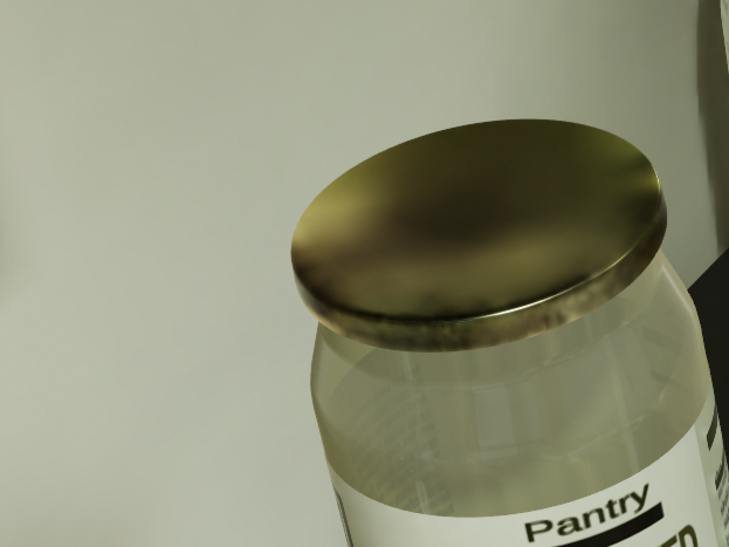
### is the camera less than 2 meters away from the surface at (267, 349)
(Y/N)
Y.

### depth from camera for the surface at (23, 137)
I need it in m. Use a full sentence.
From the viewpoint of this photo, the surface at (23, 137) is 1.27 meters away.

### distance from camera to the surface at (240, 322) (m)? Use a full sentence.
From the lens, the surface at (240, 322) is about 1.40 meters away.

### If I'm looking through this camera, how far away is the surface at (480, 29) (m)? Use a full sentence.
The surface at (480, 29) lies at roughly 1.53 meters from the camera.

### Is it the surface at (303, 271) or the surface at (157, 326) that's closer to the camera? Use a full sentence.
Between the surface at (303, 271) and the surface at (157, 326), the lens is nearest to the surface at (303, 271).

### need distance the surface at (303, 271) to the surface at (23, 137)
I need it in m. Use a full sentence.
Between the surface at (303, 271) and the surface at (23, 137), the distance is 0.54 meters.

